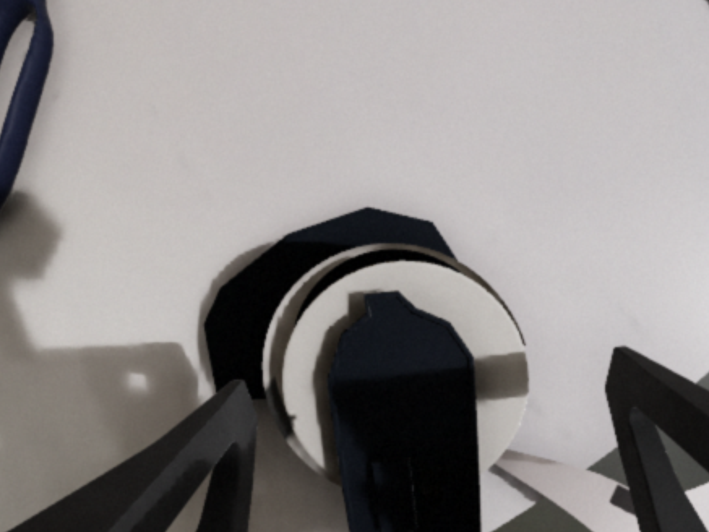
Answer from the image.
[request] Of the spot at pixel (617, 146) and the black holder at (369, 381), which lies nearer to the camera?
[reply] the black holder at (369, 381)
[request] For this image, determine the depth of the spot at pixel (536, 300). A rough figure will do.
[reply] 15 cm
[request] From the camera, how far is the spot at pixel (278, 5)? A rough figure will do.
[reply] 16 cm
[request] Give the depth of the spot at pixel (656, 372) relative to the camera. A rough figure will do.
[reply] 9 cm
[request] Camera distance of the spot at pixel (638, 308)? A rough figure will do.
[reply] 14 cm
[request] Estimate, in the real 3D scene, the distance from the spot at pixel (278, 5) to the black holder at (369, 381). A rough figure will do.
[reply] 13 cm
